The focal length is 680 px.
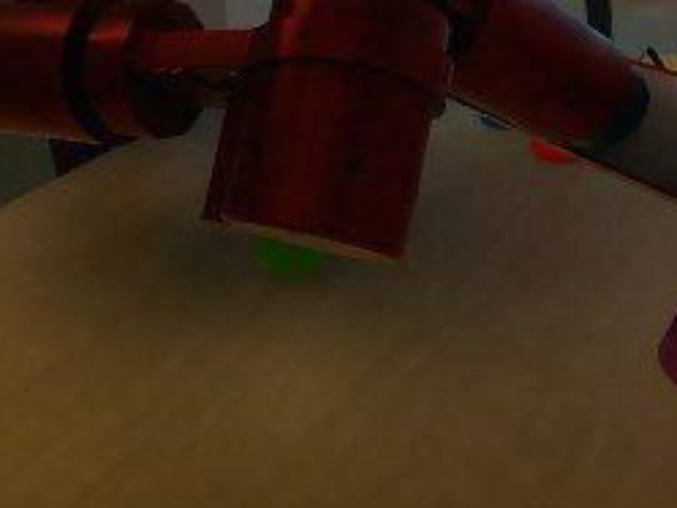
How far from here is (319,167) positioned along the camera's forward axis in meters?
0.17

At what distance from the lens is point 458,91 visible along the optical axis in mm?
239

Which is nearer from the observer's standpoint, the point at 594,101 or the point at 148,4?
the point at 148,4

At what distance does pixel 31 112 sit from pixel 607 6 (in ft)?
1.98

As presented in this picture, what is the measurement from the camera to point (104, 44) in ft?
0.69

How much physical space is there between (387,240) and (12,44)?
156 mm

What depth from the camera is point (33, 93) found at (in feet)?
0.74

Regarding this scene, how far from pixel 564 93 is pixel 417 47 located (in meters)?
0.09

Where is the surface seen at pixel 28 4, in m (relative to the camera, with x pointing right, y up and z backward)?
(-0.117, 0.095, -0.232)

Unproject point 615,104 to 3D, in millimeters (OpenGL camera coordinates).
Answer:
(98, 55, -262)

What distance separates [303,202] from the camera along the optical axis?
0.17 meters

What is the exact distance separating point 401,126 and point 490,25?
57 millimetres

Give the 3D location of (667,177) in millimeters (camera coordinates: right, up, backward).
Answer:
(117, 29, -272)

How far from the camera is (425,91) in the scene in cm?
18.5

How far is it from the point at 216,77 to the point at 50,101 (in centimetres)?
6.6

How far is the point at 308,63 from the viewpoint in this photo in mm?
177

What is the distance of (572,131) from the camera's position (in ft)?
0.88

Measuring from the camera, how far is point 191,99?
236mm
